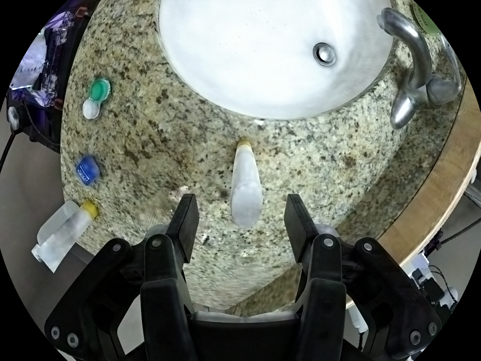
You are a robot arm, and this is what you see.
Operator: Can you tell me whether the blue dental floss box near column 90, row 169 or the white tube near column 243, row 169 is closer to the camera? Reply in plain English.
Robot: The white tube is nearer the lens.
Operator: Find the true width of the white tube near column 243, row 169. Give it in millimeters. Reply in plain English.
Robot: I'd say 20 mm.
